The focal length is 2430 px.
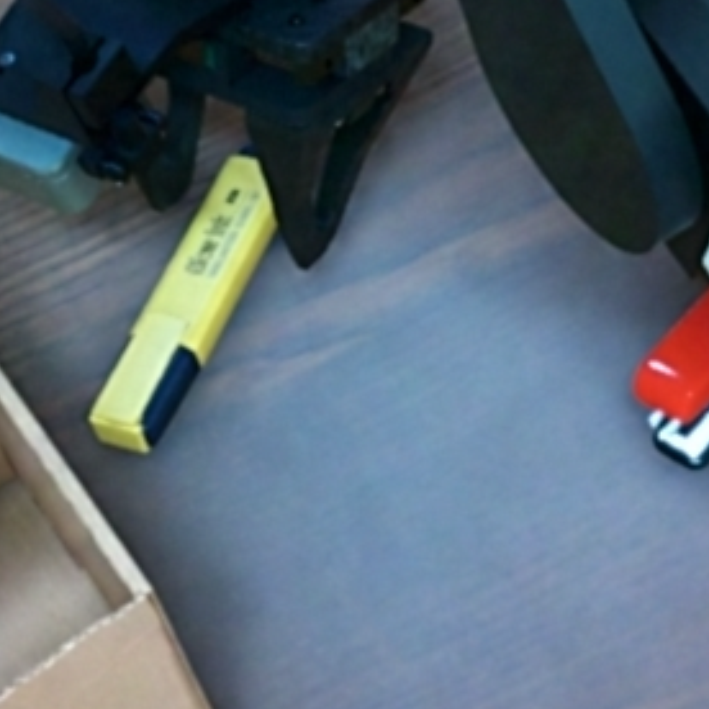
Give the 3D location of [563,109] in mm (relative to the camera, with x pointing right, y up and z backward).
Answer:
(39, 46, -458)

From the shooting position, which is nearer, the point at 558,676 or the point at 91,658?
the point at 91,658

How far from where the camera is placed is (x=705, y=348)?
2.216 ft

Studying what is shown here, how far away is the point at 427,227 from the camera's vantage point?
77.3 centimetres

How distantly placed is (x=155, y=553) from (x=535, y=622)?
0.117 metres

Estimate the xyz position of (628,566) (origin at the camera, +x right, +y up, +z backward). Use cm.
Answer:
(7.7, -5.9, -68.5)

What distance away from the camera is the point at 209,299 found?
0.754 meters

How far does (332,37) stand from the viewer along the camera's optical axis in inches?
26.65

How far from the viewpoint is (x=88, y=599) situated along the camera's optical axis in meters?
0.710

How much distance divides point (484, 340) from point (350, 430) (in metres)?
0.050

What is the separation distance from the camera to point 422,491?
2.340 feet

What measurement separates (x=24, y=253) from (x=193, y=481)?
4.57 inches

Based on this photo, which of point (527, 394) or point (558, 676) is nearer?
point (558, 676)

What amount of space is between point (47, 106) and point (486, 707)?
0.663 feet

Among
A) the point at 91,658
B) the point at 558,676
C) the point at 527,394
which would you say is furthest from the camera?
the point at 527,394

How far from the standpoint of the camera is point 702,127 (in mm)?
436

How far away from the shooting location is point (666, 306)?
0.736 m
